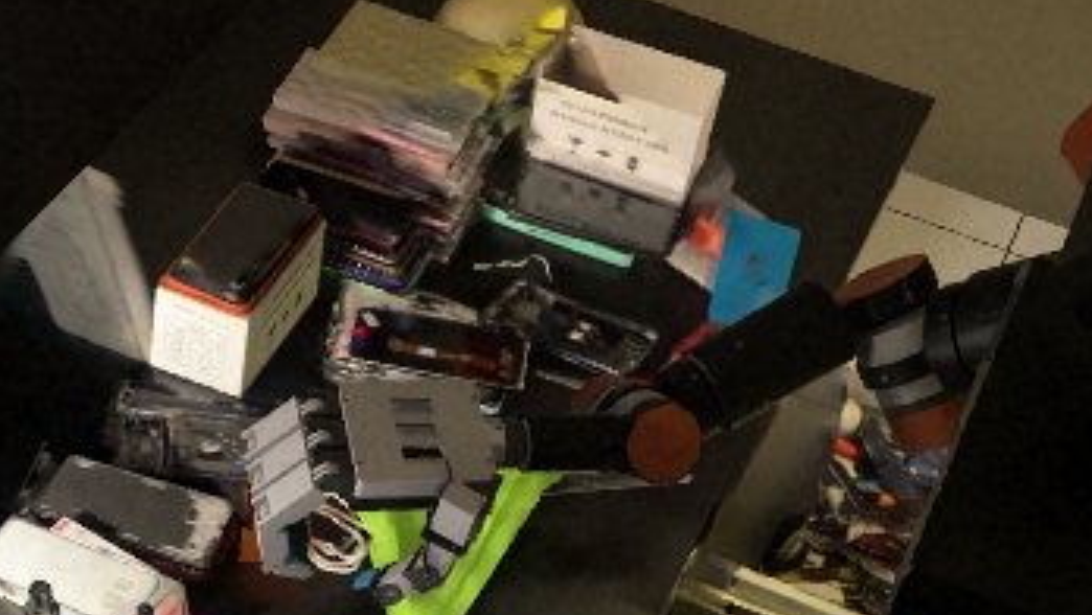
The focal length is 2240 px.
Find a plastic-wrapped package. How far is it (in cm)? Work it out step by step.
Position in the image: (400, 61)
Endpoints: (333, 32), (511, 90)
Size in the image = sqrt((511 - 333)^2 + (90 - 32)^2) = 187 px
True size: about 19.3 cm
Distance = focal length * true size / size in the image = 2240 * 19.3 / 187 = 231.2 cm
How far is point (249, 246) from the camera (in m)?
2.021
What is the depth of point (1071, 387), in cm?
129.6
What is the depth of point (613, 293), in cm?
220.0
